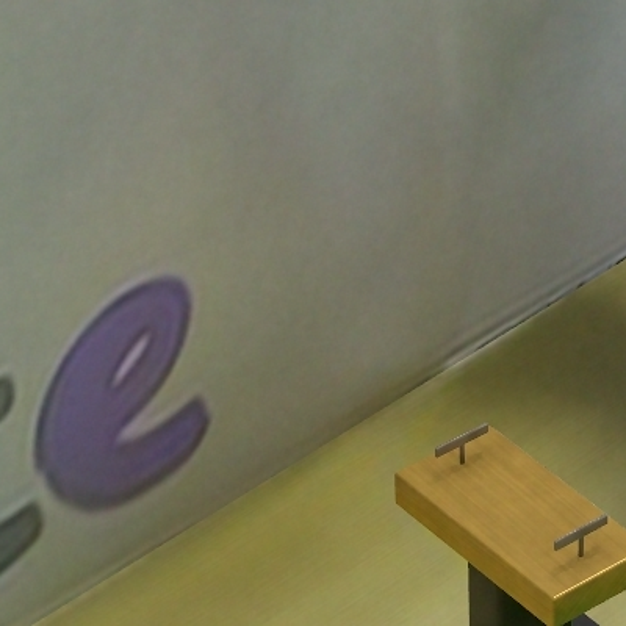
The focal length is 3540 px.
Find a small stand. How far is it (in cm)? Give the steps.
Pixel: (514, 559)
Edges: (468, 595), (558, 477)
Span in pixels = sqrt((558 - 468)^2 + (595 - 477)^2) = 148 px
True span ≈ 3.5 cm
Distance = focal length * true span / span in pixels = 3540 * 3.5 / 148 = 83.7 cm
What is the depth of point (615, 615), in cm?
89.7
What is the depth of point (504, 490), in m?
0.836
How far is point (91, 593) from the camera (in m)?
0.905
